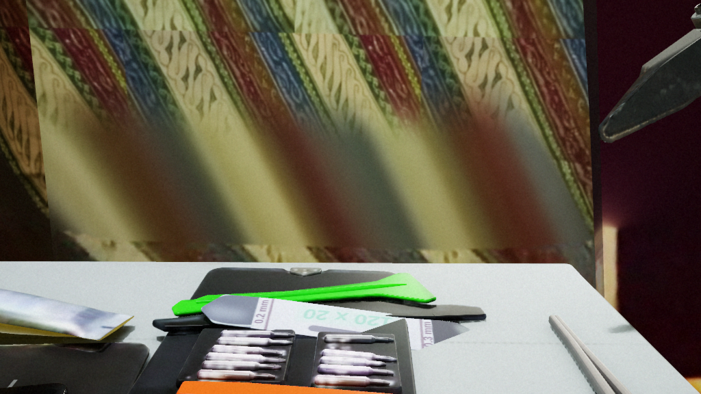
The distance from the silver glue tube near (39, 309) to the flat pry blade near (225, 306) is 76 millimeters.
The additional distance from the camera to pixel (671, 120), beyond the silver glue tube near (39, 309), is 203 millimeters.
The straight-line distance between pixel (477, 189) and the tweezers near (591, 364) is 289 millimeters.
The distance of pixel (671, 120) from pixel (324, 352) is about 353 millimeters.
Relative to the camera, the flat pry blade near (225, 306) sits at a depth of 275 millimeters.
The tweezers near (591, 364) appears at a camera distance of 246 millimeters.
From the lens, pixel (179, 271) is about 347 millimeters away.
